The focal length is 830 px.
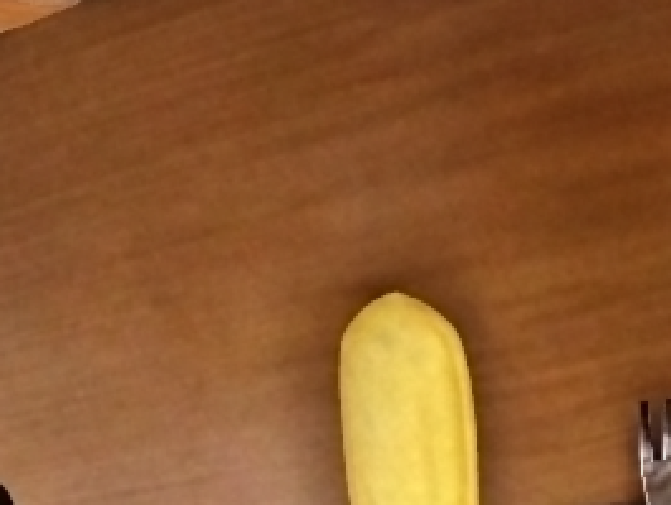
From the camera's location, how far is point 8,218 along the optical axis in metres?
0.235

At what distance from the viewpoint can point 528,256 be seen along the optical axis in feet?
0.698

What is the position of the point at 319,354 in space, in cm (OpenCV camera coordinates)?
(-0.5, 2.8, 22.4)

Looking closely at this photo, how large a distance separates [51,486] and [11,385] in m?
0.033

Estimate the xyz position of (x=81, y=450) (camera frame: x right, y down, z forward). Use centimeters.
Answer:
(-7.7, 5.9, 23.8)

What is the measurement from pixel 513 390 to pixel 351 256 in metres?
0.056

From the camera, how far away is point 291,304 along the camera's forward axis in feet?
0.734

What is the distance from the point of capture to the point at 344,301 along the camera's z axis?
22.1 centimetres

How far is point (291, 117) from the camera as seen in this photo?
22.0cm

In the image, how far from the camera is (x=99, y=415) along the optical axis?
23.6 cm

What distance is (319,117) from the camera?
21.8 centimetres

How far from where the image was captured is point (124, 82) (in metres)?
0.226

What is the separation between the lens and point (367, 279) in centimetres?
22.0

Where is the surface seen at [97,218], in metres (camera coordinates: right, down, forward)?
(-0.068, -0.009, 0.231)
